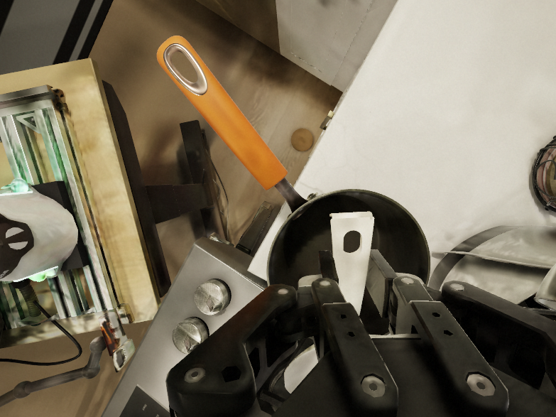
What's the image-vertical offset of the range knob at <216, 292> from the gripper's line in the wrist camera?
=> down by 13.6 cm
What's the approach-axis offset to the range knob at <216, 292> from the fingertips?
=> around 20.3 cm
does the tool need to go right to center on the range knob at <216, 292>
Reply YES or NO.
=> NO
